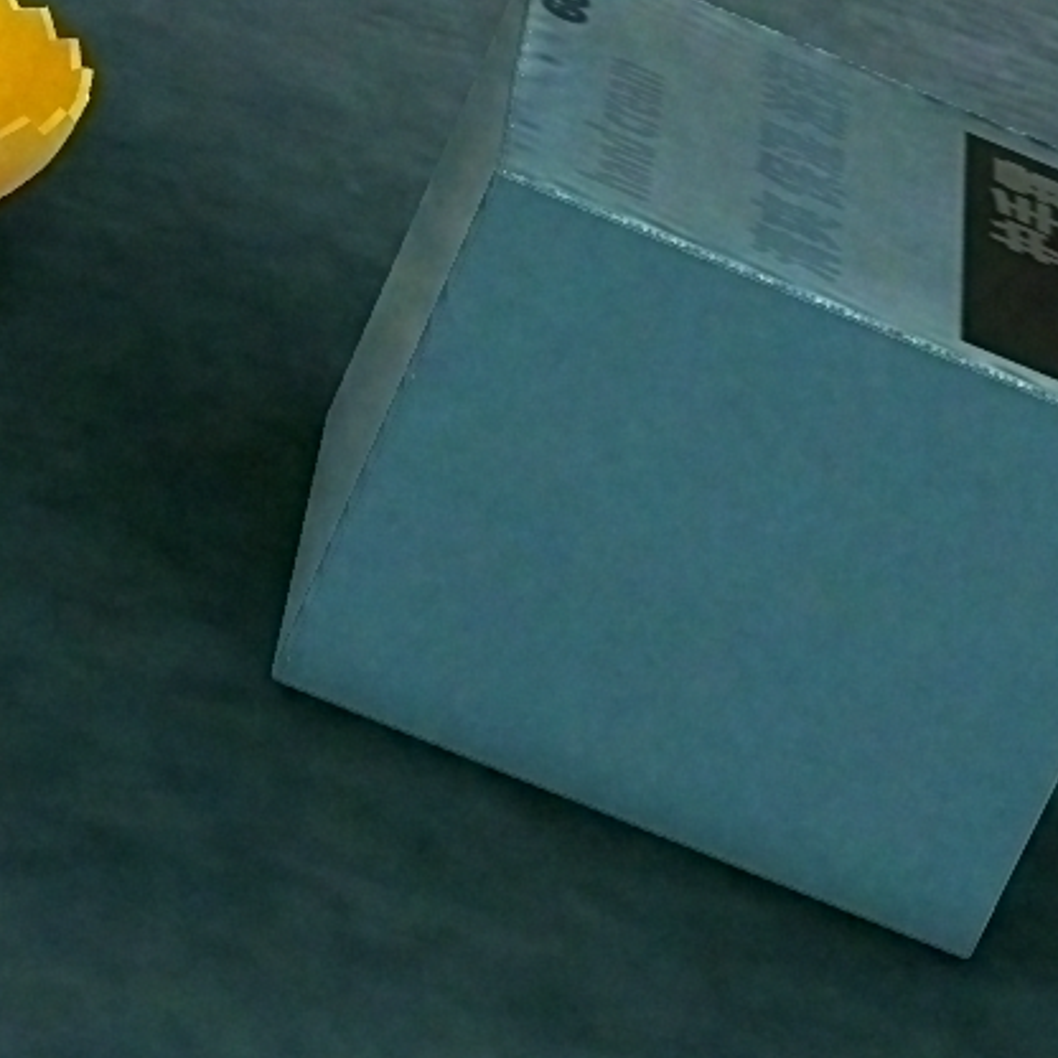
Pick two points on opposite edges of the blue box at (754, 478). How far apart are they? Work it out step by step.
Physical size ≈ 9.5 cm
Endpoints: (615, 818), (915, 89)
Size in pixels = √((915 − 615)² + (818 − 89)²) = 788 px
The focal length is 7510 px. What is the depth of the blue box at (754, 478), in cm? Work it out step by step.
Distance from the camera = focal length × physical size / size in pixels = 7510 × 9.5 / 788 = 90.5 cm
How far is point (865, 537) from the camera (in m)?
0.829
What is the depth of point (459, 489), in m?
0.829
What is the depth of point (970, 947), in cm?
84.8
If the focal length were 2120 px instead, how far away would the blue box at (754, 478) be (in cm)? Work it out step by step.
Distance from the camera = focal length × physical size / size in pixels = 2120 × 9.5 / 788 = 25.6 cm
